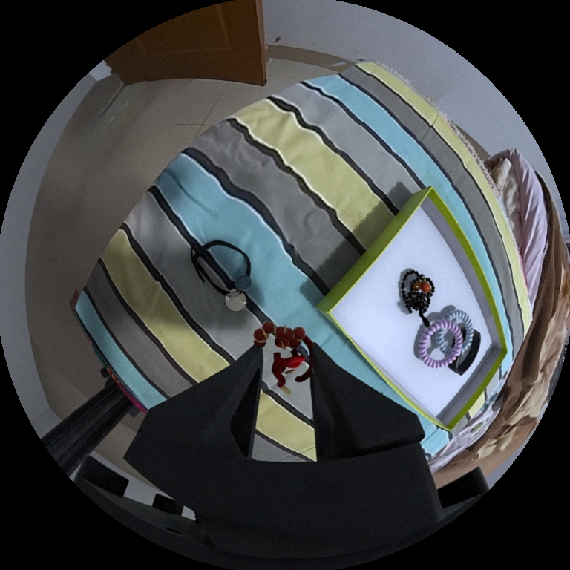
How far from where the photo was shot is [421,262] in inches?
6.53

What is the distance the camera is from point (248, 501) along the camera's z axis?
0.022m

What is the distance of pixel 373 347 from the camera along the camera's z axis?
17.3cm

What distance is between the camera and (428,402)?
185 millimetres

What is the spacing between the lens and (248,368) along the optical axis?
0.244 feet

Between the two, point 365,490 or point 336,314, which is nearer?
point 365,490

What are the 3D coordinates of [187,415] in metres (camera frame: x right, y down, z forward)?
(-0.025, 0.033, 0.039)

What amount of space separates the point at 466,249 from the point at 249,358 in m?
0.221

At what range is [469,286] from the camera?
0.559 feet

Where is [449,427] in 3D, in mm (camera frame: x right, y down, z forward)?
(238, 207, 164)

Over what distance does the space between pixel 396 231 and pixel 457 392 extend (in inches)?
10.69

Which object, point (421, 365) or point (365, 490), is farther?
point (421, 365)

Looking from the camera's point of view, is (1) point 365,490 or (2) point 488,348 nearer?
(1) point 365,490

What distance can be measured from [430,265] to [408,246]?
0.035 metres

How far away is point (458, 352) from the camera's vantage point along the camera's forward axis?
147 mm

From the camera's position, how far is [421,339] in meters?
0.166

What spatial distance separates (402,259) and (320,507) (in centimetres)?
19.1

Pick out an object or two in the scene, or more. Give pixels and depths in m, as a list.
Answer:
- dark beaded accessory (413,303): 0.163 m
- purple spiral hair tie (427,332): 0.164 m
- black hair tie (244,280): 0.152 m
- red cord bracelet (296,335): 0.098 m
- blue spiral hair tie (466,320): 0.154 m
